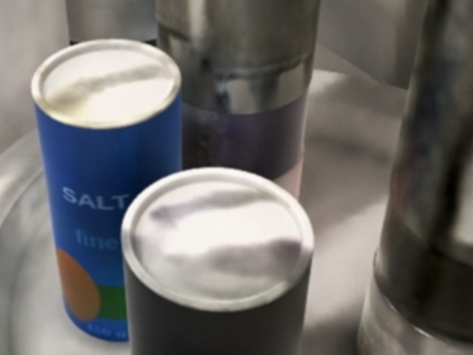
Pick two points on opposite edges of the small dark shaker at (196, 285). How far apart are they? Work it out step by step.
Physical size ≈ 3.8 cm
Edge pixels: (125, 285), (309, 285)
Size in the image = 309 - 125 = 184 px
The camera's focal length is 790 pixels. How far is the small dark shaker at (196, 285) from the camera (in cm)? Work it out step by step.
Distance from the camera = focal length * physical size / size in the image = 790 * 3.8 / 184 = 16.3 cm
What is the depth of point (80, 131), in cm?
20.2
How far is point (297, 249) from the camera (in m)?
0.17
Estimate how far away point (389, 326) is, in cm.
21.8
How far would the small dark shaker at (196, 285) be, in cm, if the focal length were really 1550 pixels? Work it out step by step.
Distance from the camera = focal length * physical size / size in the image = 1550 * 3.8 / 184 = 32.0 cm
